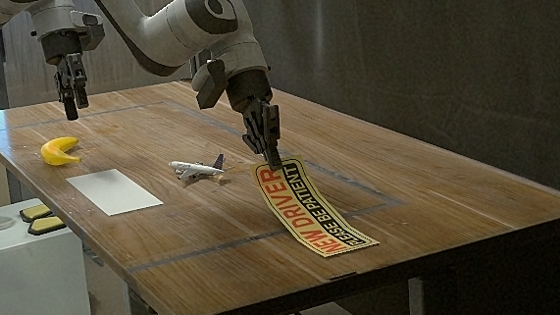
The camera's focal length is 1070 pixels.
- the yellow banana @ [56, 148] ↔ the point at [350, 210] distance: 0.71 m
- the point at [444, 78] distance from viewpoint: 2.12 m
- depth reading for the yellow banana @ [56, 148]: 2.21 m
- measured distance the point at [420, 142] to the point at [400, 94]: 0.13 m
- the point at [373, 121] observed depth: 2.36 m
- depth of the point at [335, 296]: 1.57 m
- the point at [420, 142] depth: 2.17 m
- shallower of the point at [350, 210] and the point at [400, 94]: the point at [350, 210]
